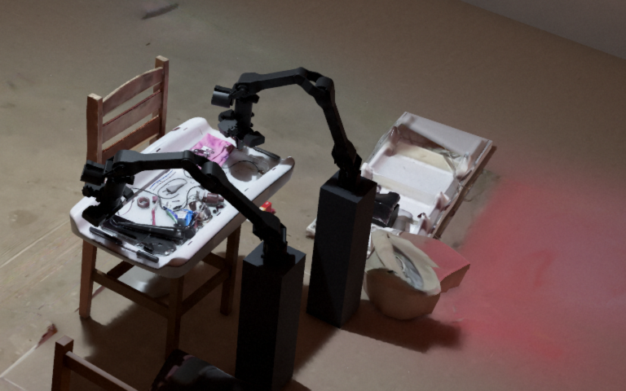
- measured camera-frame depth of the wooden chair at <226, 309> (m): 4.39
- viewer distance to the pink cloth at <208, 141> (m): 4.24
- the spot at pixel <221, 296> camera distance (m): 4.49
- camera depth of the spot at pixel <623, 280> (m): 4.87
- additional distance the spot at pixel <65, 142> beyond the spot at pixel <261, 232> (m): 1.45
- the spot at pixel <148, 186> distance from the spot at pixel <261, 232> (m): 0.51
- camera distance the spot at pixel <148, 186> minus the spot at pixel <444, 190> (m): -1.07
